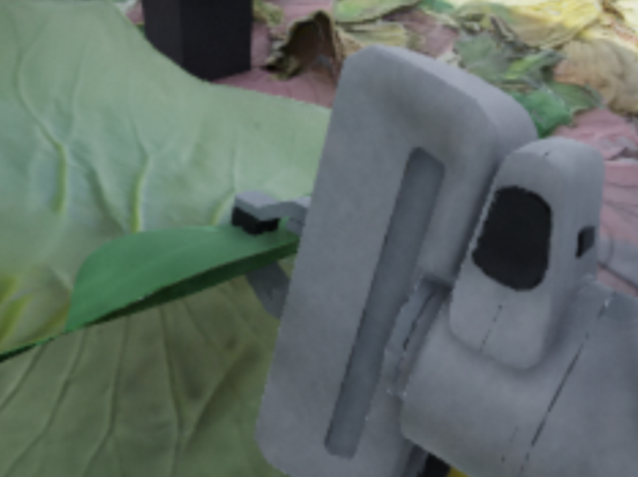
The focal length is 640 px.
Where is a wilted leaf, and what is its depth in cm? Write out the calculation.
Position in the image: (535, 23)
Edge pixels: (455, 12), (564, 31)
Size in the image = √((564 − 455)² + (31 − 12)²) = 111 px
Real size ≈ 23.9 cm
Distance = focal length × real size / size in the image = 640 × 23.9 / 111 = 137.8 cm
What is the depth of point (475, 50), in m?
1.302
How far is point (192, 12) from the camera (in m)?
1.042
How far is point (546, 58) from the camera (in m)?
1.272
